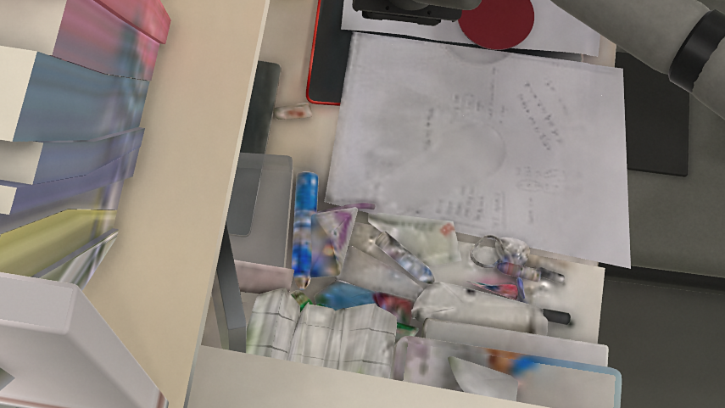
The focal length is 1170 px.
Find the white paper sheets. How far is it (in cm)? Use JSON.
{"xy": [516, 153], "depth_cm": 126.2}
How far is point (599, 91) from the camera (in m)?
1.29
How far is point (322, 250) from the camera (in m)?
1.19
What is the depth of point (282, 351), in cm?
108.8
